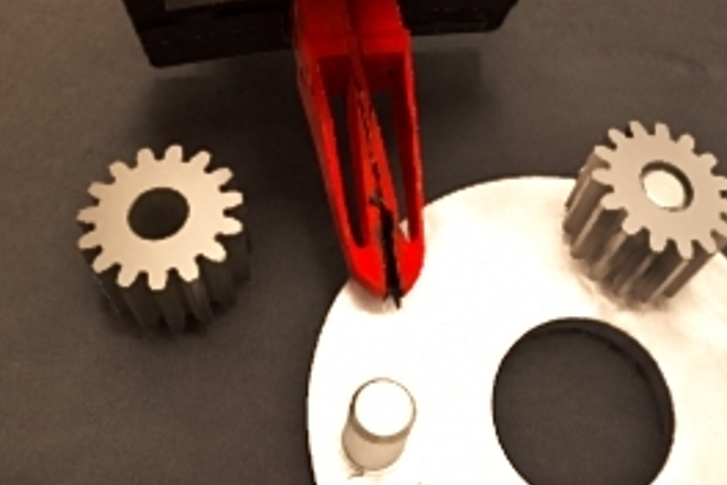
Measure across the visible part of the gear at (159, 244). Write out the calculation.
Physical size: about 4.0 cm
Edges: (99, 280), (242, 195)
Size in the image = sqrt((242 - 99)^2 + (280 - 195)^2) = 166 px
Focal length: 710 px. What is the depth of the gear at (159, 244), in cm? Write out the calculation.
Distance from the camera = focal length * physical size / size in the image = 710 * 4.0 / 166 = 17.1 cm
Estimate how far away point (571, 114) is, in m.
0.21
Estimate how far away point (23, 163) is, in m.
0.21
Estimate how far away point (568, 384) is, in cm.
17.9
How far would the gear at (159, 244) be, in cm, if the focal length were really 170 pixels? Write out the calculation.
Distance from the camera = focal length * physical size / size in the image = 170 * 4.0 / 166 = 4.1 cm
